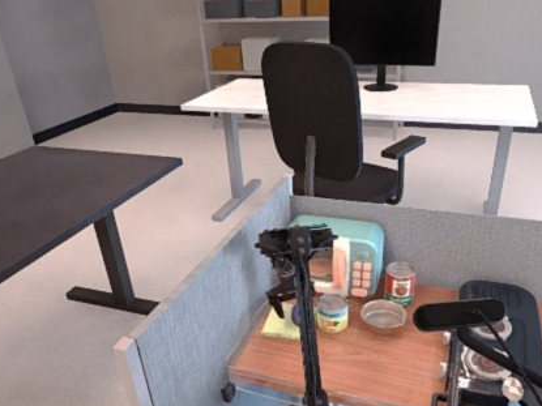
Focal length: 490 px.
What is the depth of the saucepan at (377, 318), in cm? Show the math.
Real size ≈ 9.4 cm
Edge pixels: (361, 318), (405, 318)
Size in the image = 405 − 361 = 44 px
Distance from the camera = focal length × real size / size in the image = 490 × 9.4 / 44 = 104.7 cm
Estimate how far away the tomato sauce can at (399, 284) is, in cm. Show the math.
Real size ≈ 6.1 cm
Edge pixels: (385, 283), (413, 285)
Size in the image = √((413 − 385)² + (285 − 283)²) = 28 px
Distance from the camera = focal length × real size / size in the image = 490 × 6.1 / 28 = 106.8 cm
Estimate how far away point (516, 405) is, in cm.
76.7
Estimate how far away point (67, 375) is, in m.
1.93
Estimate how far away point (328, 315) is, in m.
1.01
